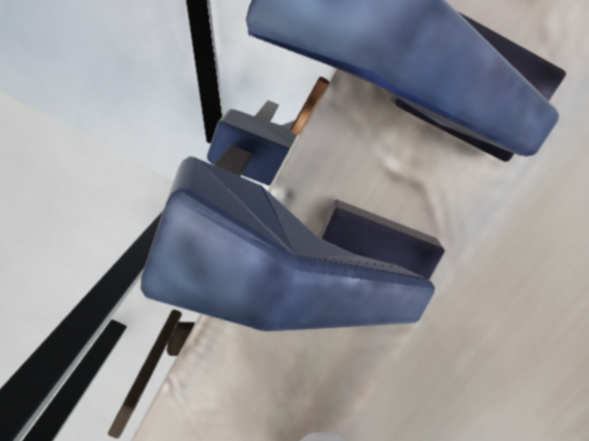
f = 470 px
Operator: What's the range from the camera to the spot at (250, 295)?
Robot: 92 mm
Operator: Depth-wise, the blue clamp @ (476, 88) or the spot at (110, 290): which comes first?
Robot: the blue clamp @ (476, 88)
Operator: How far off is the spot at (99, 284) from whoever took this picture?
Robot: 583 mm
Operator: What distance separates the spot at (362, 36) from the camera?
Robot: 76 mm
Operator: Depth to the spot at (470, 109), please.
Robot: 90 mm
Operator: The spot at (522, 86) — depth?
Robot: 93 mm
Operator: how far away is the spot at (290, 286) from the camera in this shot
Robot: 92 mm
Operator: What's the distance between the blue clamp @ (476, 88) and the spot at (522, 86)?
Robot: 12 mm
